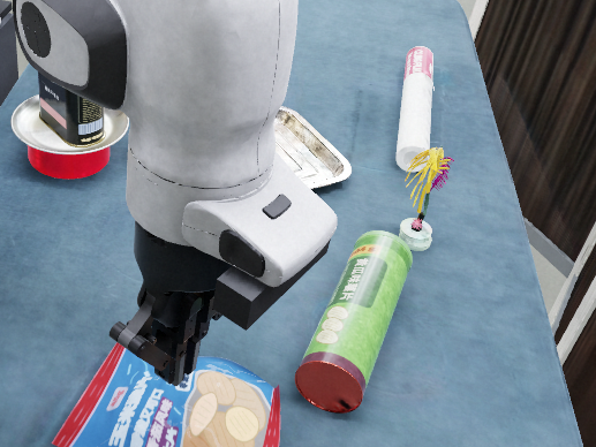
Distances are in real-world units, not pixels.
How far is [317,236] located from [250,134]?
0.076m

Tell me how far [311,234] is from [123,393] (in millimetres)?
333

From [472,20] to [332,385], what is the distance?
1.374m

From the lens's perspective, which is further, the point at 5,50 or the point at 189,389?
the point at 5,50

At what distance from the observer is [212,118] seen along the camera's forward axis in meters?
0.412

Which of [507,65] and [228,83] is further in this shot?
[507,65]

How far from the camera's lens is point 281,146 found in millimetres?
1088

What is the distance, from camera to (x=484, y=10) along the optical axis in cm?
188.7

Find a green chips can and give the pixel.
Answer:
(339, 355)

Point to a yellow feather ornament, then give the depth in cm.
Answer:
(410, 227), 97.4 cm

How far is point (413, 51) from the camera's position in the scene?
128.5 centimetres

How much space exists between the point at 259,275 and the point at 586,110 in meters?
1.415

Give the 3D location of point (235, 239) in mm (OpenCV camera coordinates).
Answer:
(-35, 9, 449)

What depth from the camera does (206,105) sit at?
1.332 feet

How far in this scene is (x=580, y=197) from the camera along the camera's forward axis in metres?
1.767

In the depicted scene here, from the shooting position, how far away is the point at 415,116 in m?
1.122

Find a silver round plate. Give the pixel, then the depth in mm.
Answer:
[37, 136], 949 mm

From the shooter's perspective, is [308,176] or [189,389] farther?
[308,176]

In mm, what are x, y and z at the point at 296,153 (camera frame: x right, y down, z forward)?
(-2, -95, 1081)

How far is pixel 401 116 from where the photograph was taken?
114.5 cm
